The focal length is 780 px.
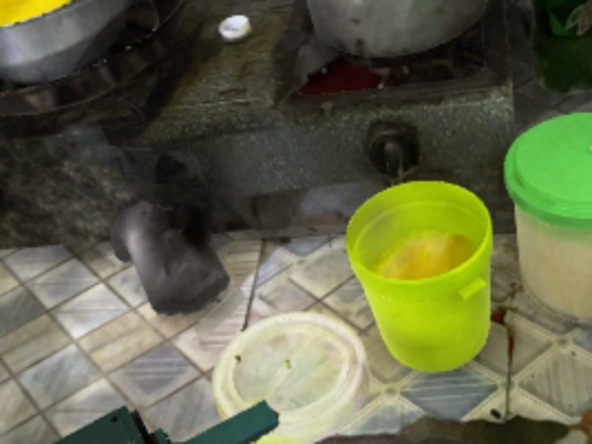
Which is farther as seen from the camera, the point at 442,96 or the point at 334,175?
the point at 334,175

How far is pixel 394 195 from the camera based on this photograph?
27.41 inches

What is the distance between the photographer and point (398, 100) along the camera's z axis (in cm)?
71.1

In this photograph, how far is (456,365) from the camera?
69.1 centimetres

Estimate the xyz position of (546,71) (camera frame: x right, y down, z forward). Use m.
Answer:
(0.309, -0.185, 0.931)

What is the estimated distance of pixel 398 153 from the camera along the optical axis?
72.2 cm

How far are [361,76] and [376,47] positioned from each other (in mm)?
36

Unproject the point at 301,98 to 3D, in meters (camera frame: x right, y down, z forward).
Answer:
(0.006, -0.120, 0.748)

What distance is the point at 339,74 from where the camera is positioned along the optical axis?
0.772 metres

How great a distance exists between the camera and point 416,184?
69.0cm

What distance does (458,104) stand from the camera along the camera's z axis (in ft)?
2.308

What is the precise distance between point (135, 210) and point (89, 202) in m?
0.057

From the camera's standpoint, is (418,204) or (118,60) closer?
(418,204)

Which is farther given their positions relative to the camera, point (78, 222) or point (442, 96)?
point (78, 222)

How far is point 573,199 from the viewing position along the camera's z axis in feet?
1.984

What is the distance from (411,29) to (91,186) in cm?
38.0

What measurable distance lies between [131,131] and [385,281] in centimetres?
32.3
